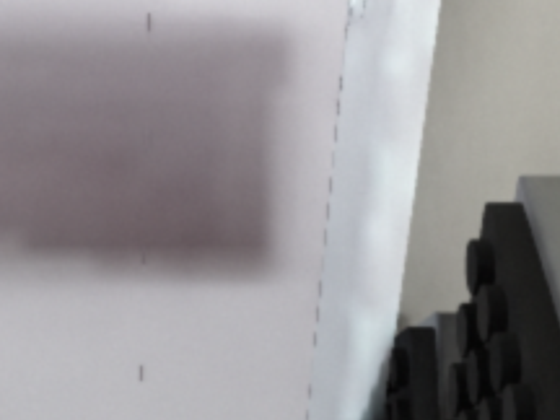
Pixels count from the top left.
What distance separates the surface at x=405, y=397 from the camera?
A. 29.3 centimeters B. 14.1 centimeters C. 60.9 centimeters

B

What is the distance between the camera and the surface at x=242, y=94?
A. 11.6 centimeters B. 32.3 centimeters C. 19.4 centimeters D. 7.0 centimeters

A

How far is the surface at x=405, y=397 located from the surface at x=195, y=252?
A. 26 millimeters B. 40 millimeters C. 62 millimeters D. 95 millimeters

A

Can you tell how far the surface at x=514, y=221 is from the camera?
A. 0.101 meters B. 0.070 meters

A

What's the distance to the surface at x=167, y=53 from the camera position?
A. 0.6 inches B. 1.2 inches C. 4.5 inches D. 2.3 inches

C

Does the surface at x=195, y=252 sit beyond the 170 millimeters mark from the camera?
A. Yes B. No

B

